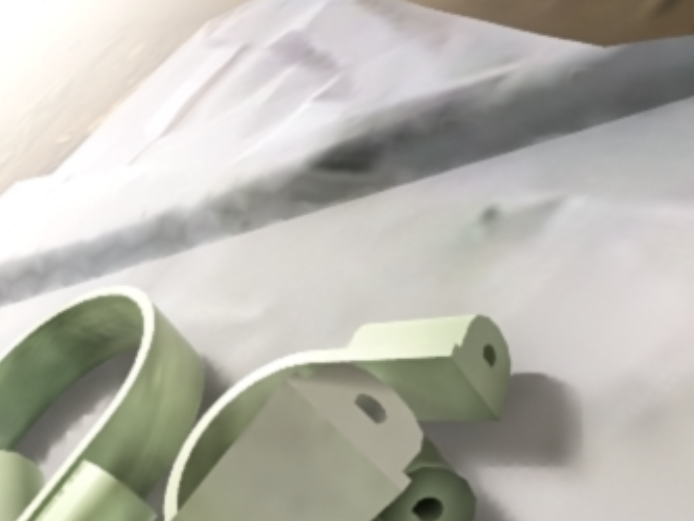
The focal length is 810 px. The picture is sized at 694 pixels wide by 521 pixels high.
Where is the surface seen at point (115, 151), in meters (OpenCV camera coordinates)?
(-0.099, -0.045, 0.344)

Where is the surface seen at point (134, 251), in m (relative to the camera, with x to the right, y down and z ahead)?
(-0.075, -0.003, 0.279)

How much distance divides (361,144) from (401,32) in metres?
0.060

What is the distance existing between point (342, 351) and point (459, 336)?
2.3cm

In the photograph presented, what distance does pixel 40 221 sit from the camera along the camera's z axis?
1.083ft

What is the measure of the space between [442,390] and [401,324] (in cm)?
1.5

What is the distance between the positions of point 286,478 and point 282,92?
203 millimetres

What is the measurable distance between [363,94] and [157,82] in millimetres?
158

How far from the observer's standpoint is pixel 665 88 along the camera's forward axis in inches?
7.38

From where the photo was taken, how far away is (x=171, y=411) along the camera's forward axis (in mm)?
186

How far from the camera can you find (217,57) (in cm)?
34.9

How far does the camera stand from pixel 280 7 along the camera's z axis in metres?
0.350

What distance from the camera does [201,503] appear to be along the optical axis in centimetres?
11.3

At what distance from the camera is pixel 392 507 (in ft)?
0.397

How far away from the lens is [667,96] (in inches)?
7.39

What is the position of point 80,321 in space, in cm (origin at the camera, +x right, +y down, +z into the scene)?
(-7.8, 1.8, 22.9)

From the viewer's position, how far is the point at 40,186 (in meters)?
0.363
